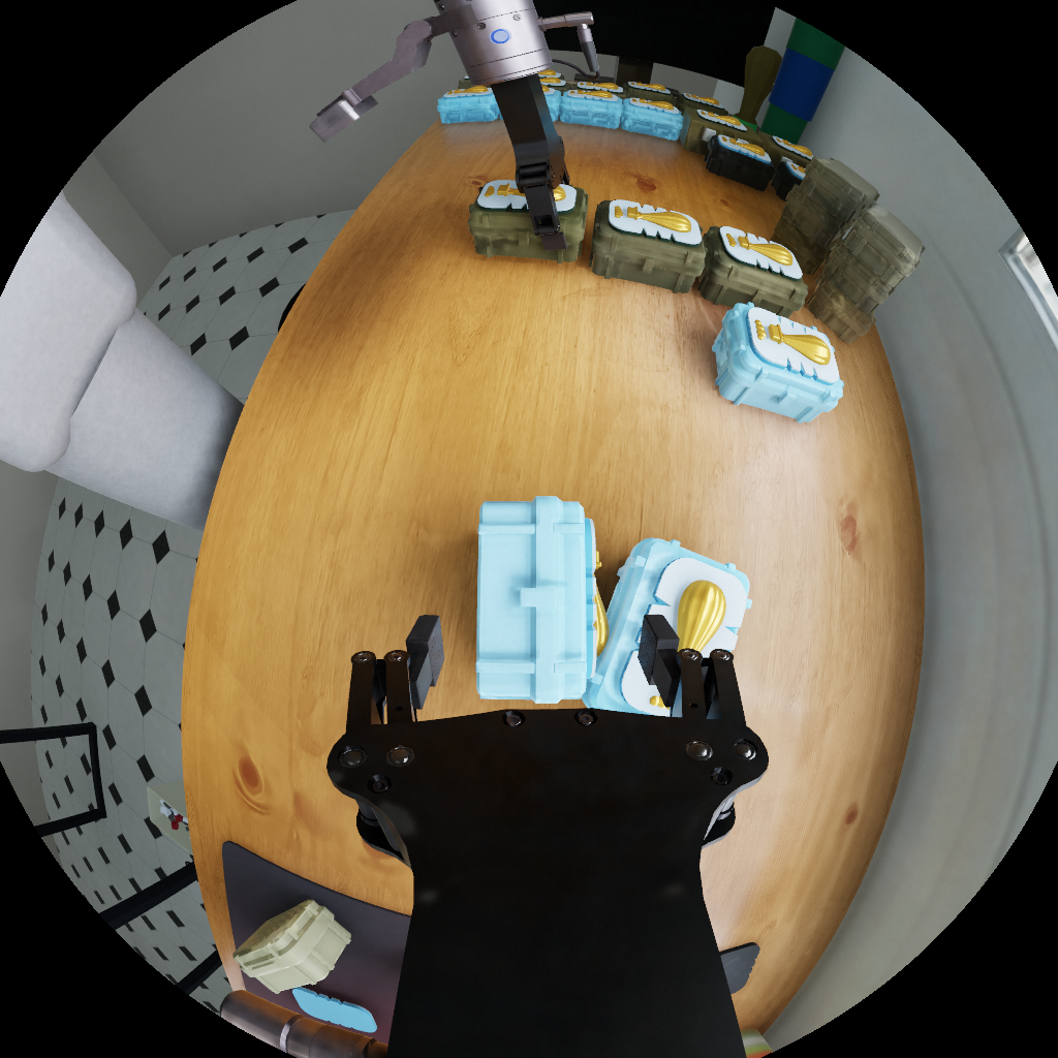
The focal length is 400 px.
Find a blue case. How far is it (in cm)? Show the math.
Position in the image: (556, 647)
Endpoints: (541, 703), (545, 496)
Size in the image = √((545 − 541)² + (703 − 496)²) = 207 px
Real size ≈ 9.3 cm
Depth = focal length × real size / size in the image = 400 × 9.3 / 207 = 18.0 cm
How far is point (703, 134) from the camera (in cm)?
34.0
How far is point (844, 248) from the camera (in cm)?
21.4
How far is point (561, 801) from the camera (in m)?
0.058
